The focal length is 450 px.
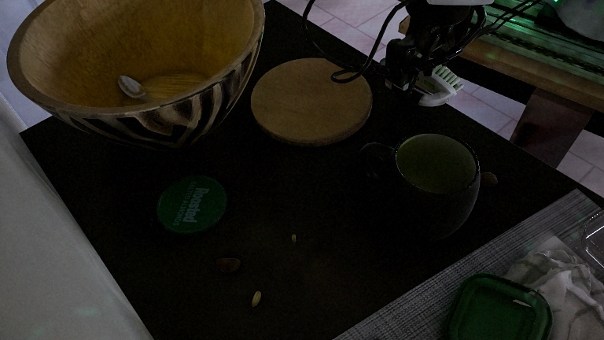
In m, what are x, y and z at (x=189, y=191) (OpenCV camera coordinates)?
(-0.146, 0.028, 0.579)

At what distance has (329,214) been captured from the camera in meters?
0.555

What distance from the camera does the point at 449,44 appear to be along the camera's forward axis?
572 millimetres

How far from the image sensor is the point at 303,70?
2.322 ft

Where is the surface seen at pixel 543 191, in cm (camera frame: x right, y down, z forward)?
(30.4, 2.7, 56.2)

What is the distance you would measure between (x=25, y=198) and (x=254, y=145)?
354mm

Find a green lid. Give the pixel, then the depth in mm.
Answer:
(195, 204), 566 mm

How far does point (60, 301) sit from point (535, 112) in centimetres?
79.0

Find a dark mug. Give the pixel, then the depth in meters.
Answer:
(414, 194), 0.444 meters

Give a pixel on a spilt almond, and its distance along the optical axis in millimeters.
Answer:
[225,262], 510 millimeters

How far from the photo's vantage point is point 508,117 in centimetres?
164.2

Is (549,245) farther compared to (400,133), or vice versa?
(400,133)

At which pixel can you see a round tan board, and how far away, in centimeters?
[329, 112], 64.9 centimeters

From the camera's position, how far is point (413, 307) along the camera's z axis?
0.477 metres

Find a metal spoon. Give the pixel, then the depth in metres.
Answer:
(123, 82), 0.673 metres

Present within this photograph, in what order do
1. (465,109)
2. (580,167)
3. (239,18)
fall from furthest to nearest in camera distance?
1. (465,109)
2. (580,167)
3. (239,18)

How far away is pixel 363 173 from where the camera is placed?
53.8 cm

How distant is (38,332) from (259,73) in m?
0.619

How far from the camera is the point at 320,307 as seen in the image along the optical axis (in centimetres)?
48.4

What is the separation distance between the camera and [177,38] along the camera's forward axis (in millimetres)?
695

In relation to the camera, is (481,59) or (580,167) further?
(580,167)

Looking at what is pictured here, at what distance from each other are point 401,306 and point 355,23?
1.760 meters
